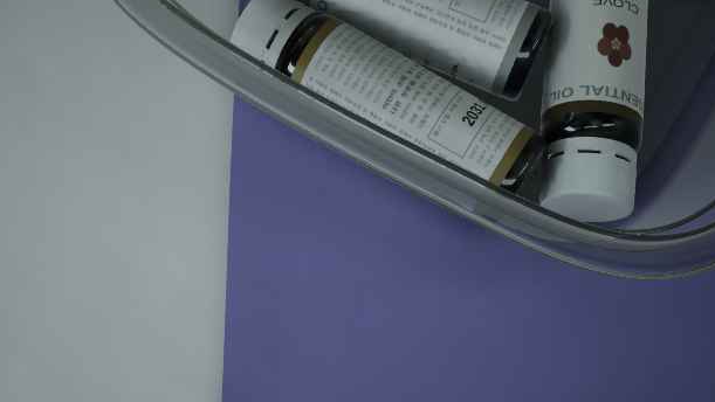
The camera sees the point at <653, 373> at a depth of 201 mm.
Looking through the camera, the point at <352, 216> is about 212 mm away.
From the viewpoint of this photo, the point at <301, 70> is 201 mm away.
